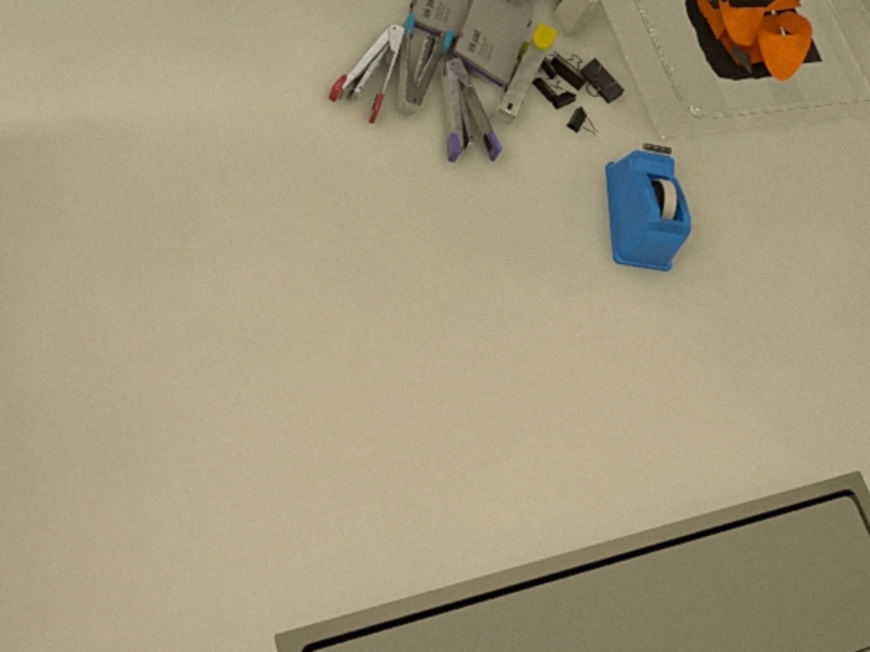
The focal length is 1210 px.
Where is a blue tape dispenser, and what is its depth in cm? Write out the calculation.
Pixel: (647, 226)
Edge pixels: (643, 142), (654, 270)
Size in pixels = √((654 - 643)² + (270 - 142)²) = 128 px
Actual size ≈ 10.7 cm
Distance = focal length · actual size / size in pixels = 1210 · 10.7 / 128 = 101.1 cm
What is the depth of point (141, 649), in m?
0.754
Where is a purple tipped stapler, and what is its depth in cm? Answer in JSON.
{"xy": [462, 132], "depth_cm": 99.2}
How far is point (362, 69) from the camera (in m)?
0.988
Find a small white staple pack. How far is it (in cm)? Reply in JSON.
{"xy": [566, 21], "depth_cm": 109.4}
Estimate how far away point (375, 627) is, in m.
0.807
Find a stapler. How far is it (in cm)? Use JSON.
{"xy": [382, 47], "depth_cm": 100.4}
